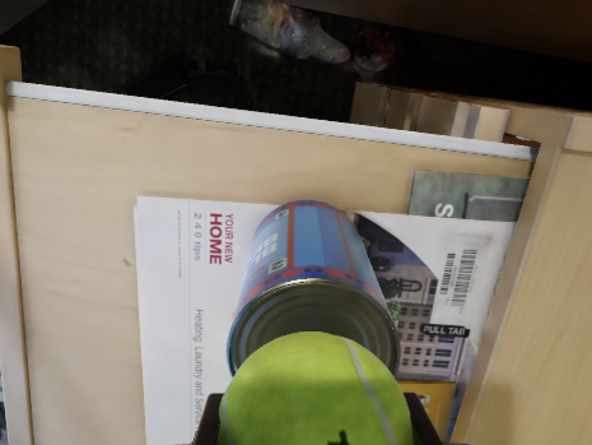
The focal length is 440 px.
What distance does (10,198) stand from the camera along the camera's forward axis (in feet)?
0.92

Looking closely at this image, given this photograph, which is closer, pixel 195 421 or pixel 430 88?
pixel 195 421

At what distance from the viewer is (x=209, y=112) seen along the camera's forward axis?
267 millimetres

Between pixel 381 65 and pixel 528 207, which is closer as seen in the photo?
pixel 528 207

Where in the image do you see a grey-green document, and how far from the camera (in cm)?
(432, 198), 28.3 cm

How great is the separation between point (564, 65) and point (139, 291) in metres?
0.99

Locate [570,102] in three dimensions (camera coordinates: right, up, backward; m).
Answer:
(0.587, 0.255, -0.953)

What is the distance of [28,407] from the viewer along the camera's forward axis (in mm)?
334

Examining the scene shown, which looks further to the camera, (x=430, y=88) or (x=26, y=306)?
(x=430, y=88)

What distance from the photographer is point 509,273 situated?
0.905ft

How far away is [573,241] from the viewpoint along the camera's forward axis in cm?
26.0

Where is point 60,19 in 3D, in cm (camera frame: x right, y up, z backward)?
(-47.4, 40.7, -88.1)

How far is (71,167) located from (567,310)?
320 mm

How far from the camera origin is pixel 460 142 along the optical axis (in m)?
0.28

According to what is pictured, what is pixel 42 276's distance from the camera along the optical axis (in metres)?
0.30

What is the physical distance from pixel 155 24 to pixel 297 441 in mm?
936

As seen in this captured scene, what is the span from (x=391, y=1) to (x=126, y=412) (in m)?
0.55

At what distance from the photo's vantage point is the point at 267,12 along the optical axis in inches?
34.22
